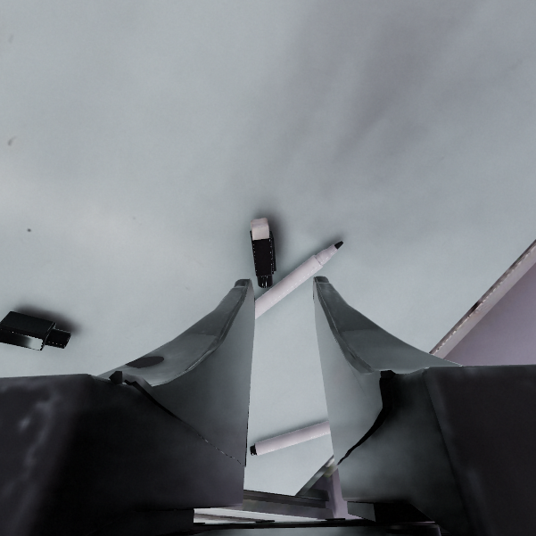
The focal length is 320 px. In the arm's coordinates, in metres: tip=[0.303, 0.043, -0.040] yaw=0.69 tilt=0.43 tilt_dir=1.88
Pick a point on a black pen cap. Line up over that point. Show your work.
Black pen cap: pixel (258, 236)
Going straight down, the gripper lands at: (270, 225)
Offset right in the image ≈ -0.009 m
Offset up in the image ≈ 0.001 m
Image right, in the arm's axes = (cos(yaw), sin(yaw)) = (cos(0.69), sin(0.69)) = (0.771, 0.637)
Image up, in the arm's axes = (-sin(yaw), cos(yaw)) = (-0.637, 0.771)
Move = offset right * image right + offset up * image up = -0.009 * (0.771, 0.637) + 0.001 * (-0.637, 0.771) = (-0.008, -0.005) m
New position = tip + move = (0.303, 0.043) + (-0.008, -0.005) = (0.295, 0.038) m
Length of the move = sqrt((-0.008)^2 + (-0.005)^2) = 0.009 m
Lined up before moving (within 0.02 m)? 0.009 < 0.02, so yes
